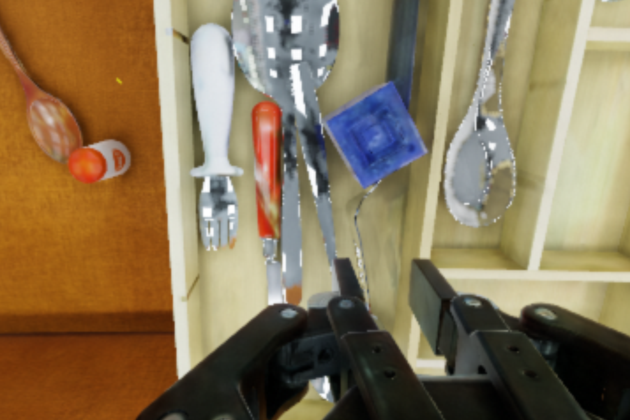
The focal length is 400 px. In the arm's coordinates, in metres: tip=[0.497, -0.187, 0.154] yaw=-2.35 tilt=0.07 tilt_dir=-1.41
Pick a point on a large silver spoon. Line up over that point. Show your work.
Large silver spoon: pixel (288, 6)
Where the gripper would land: (342, 224)
Gap right in the picture ~ -0.034 m
Gap up in the picture ~ 0.131 m
Picture right, in the arm's axes = (cos(yaw), sin(yaw)) = (cos(-2.35), sin(-2.35)) = (-0.703, -0.711)
Picture up, in the arm's axes = (-sin(yaw), cos(yaw)) = (0.711, -0.703)
Move = gap right * picture right + gap up * picture up = -0.034 * (-0.703, -0.711) + 0.131 * (0.711, -0.703) = (0.117, -0.068) m
New position = tip + move = (0.497, -0.187) + (0.117, -0.068) = (0.614, -0.255) m
Length of the move = sqrt(0.117**2 + (-0.068)**2) = 0.135 m
Lined up to begin with (within 0.02 m)? 0.135 >= 0.02, so no
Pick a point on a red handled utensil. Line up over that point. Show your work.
Red handled utensil: pixel (265, 150)
Where the gripper would land: (342, 224)
Gap right in the picture ~ -0.050 m
Gap up in the picture ~ 0.051 m
Picture right, in the arm's axes = (cos(yaw), sin(yaw)) = (cos(-2.35), sin(-2.35)) = (-0.703, -0.711)
Picture up, in the arm's axes = (-sin(yaw), cos(yaw)) = (0.711, -0.703)
Move = gap right * picture right + gap up * picture up = -0.050 * (-0.703, -0.711) + 0.051 * (0.711, -0.703) = (0.071, 0.000) m
New position = tip + move = (0.497, -0.187) + (0.071, 0.000) = (0.568, -0.187) m
Length of the move = sqrt(0.071**2 + 0.000**2) = 0.071 m
Lined up to begin with (within 0.02 m)? 0.071 >= 0.02, so no
